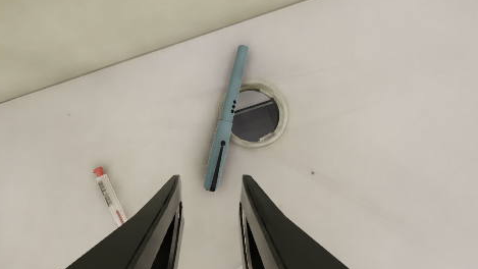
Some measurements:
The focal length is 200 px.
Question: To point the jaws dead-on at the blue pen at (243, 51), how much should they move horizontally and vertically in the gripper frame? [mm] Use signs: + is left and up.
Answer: [-31, 44]

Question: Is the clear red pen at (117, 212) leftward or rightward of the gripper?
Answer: left

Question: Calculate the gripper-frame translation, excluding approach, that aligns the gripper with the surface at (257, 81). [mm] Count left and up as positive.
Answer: [-46, 17]

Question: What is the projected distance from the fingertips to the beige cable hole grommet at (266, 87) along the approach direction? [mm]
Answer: 119

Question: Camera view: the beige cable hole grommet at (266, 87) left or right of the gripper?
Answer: right

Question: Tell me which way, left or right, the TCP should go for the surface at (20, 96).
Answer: left

